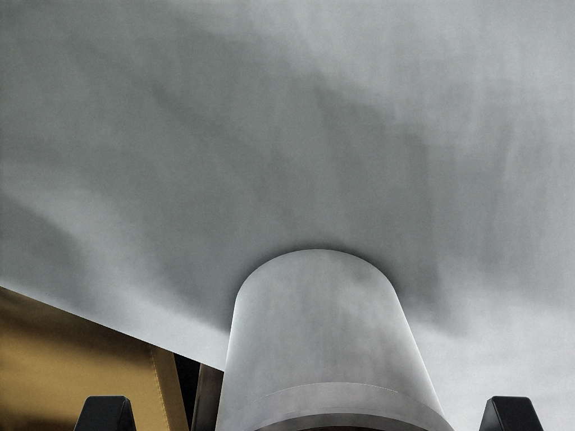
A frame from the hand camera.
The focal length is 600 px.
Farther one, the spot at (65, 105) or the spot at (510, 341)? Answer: spot at (510, 341)
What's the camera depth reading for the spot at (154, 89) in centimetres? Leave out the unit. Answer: 10.7
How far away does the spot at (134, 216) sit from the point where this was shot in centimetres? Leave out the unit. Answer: 12.2
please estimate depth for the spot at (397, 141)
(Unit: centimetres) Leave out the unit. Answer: 11.3
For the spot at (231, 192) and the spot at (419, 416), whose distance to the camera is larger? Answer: spot at (231, 192)
